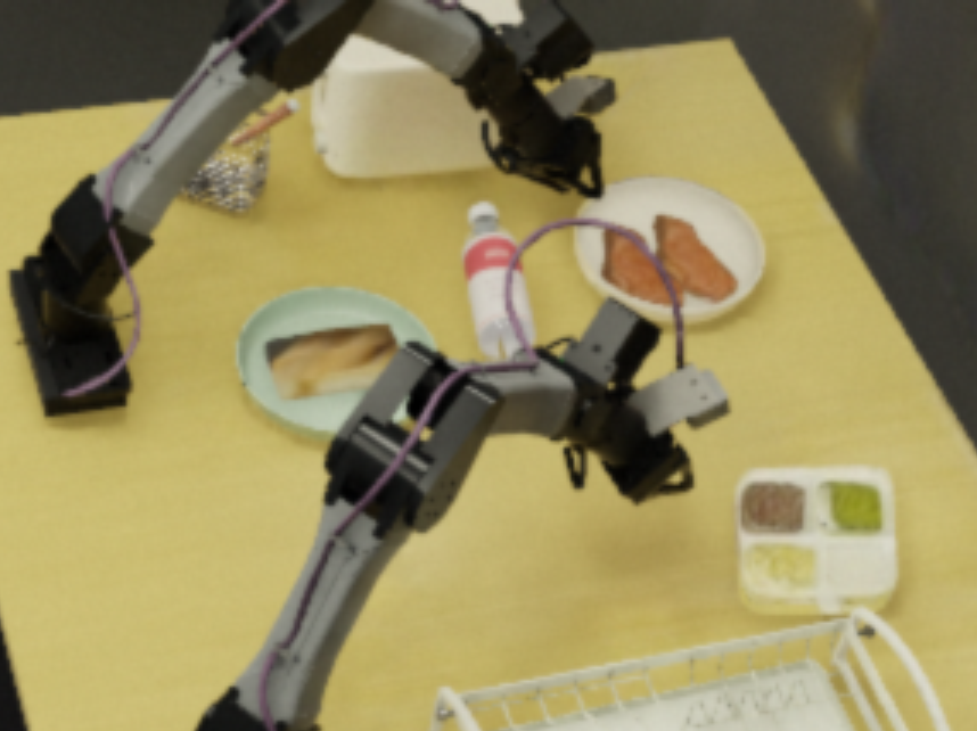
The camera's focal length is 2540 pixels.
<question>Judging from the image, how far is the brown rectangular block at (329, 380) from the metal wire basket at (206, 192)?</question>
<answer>Roughly 0.29 meters</answer>
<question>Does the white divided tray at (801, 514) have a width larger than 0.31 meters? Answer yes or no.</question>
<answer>No</answer>
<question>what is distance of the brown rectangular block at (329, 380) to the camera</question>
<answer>Roughly 2.52 meters</answer>
